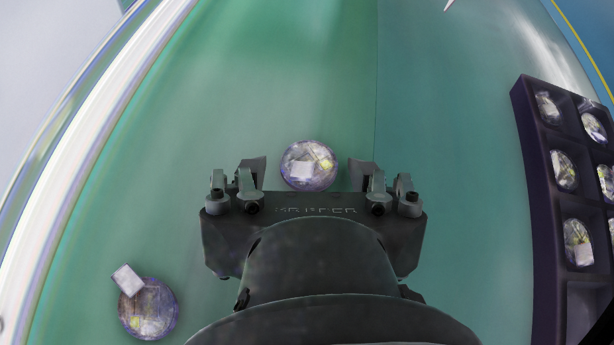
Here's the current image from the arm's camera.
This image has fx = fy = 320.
With depth held fixed, what translation aligns the gripper with the surface at (607,138)? Answer: right: 334 mm, up: 19 mm
how far sideways is the surface at (516,93) from the tool tip Answer: right: 217 mm
What side-to-side motion aligns the claw with the surface at (526,94)? Answer: right: 214 mm
remaining gripper advance to the surface at (526,94)? Answer: 30 mm
depth from camera for the surface at (516,93) Answer: 273 mm
